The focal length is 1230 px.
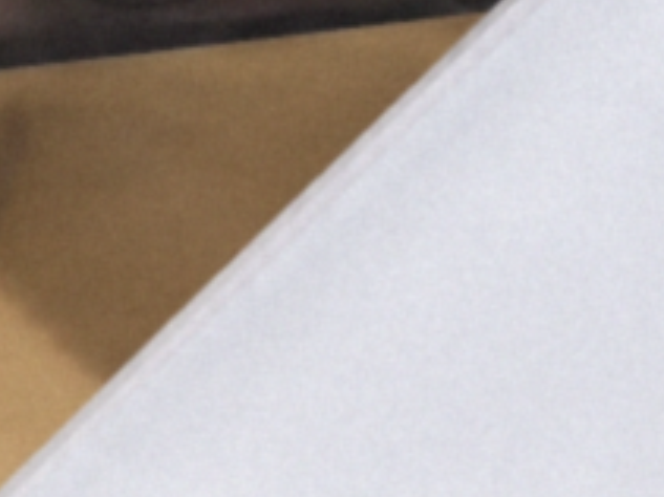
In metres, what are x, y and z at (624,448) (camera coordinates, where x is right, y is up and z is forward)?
(0.033, -0.023, 0.138)

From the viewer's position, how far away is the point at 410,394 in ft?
0.431

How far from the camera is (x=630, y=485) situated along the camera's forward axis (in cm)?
13.9

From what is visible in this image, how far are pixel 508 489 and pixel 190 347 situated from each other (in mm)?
38

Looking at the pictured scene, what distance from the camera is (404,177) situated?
130mm

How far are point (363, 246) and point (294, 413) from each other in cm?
1.8

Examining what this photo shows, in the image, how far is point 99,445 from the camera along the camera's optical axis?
124mm

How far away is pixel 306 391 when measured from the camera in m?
0.128

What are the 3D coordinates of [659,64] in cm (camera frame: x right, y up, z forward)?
(3.7, 2.1, 13.7)

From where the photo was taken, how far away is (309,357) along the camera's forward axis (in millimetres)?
128

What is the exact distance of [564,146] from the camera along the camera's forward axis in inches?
5.30

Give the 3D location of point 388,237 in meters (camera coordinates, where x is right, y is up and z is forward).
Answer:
(0.006, 0.001, 0.130)

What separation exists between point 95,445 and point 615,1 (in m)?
0.072

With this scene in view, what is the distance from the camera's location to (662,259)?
0.139 m

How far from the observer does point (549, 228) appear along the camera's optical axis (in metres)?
0.135
